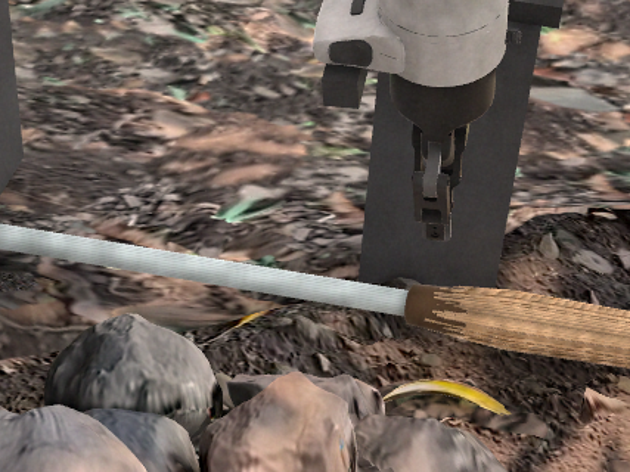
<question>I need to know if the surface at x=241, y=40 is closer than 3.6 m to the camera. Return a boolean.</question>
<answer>True</answer>
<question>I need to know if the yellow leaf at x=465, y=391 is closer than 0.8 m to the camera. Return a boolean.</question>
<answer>False</answer>
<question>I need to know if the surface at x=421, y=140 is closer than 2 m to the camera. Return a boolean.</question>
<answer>True</answer>
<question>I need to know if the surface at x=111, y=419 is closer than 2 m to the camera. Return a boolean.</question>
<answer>True</answer>
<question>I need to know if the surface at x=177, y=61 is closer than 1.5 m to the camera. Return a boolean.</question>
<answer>False</answer>
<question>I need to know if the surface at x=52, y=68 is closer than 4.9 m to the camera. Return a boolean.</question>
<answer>True</answer>
